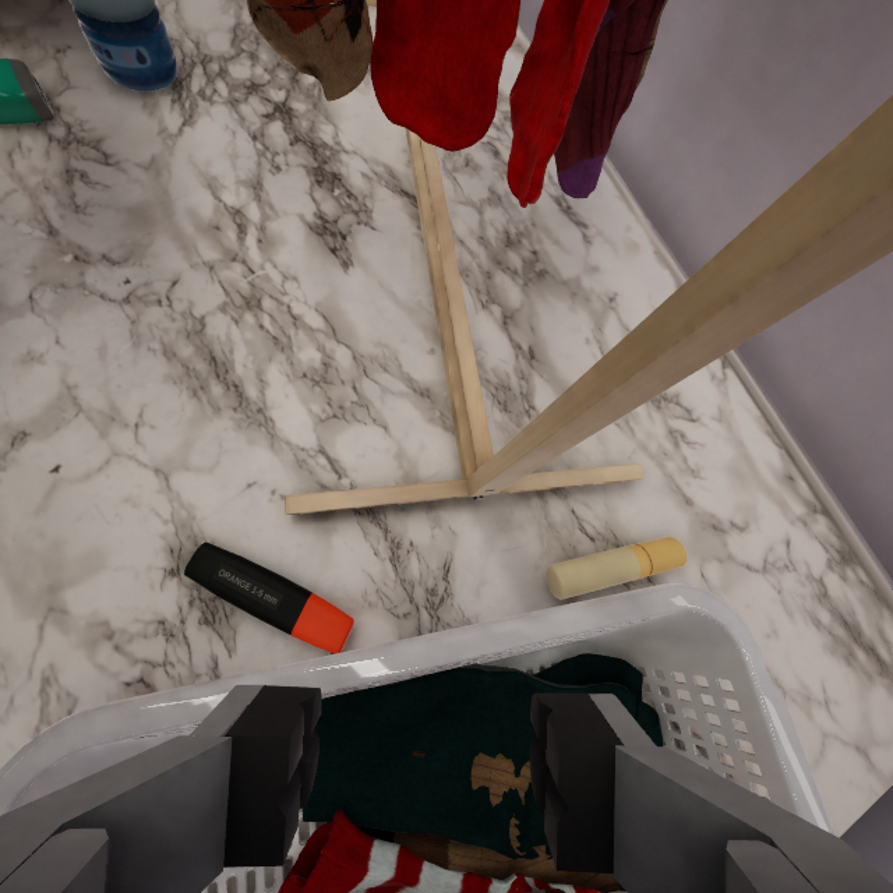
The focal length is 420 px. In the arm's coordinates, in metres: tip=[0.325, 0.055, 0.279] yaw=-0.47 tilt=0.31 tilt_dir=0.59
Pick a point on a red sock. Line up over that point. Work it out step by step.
Red sock: at (546, 108)
Going straight down, the gripper lands at: (379, 622)
Gap right in the image ≈ 0.067 m
Gap up in the image ≈ 0.294 m
Image right, in the arm's axes = (cos(yaw), sin(yaw)) = (cos(-0.47), sin(-0.47)) = (0.892, -0.453)
Image up, in the arm's axes = (-sin(yaw), cos(yaw)) = (0.453, 0.892)
Move = gap right × image right + gap up × image up = 0.067 × (0.892, -0.453) + 0.294 × (0.453, 0.892) = (0.193, 0.232) m
Target = tip + move = (0.325, 0.055) + (0.193, 0.232) = (0.518, 0.287) m
Distance to move = √(0.193² + 0.232²) = 0.302 m
Lined up before moving (within 0.02 m)? 0.302 ≥ 0.02, so no
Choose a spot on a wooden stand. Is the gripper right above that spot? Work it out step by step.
Wooden stand: at (696, 328)
Going straight down, the gripper lands at: (379, 622)
Gap right in the image ≈ 0.058 m
Gap up in the image ≈ 0.084 m
Image right, in the arm's axes = (cos(yaw), sin(yaw)) = (cos(-0.47), sin(-0.47)) = (0.892, -0.453)
Image up, in the arm's axes = (-sin(yaw), cos(yaw)) = (0.453, 0.892)
Move = gap right × image right + gap up × image up = 0.058 × (0.892, -0.453) + 0.084 × (0.453, 0.892) = (0.090, 0.049) m
Target = tip + move = (0.325, 0.055) + (0.090, 0.049) = (0.415, 0.104) m
Distance to move = √(0.090² + 0.049²) = 0.102 m
Lined up (within 0.02 m)? 0.102 ≥ 0.02, so no
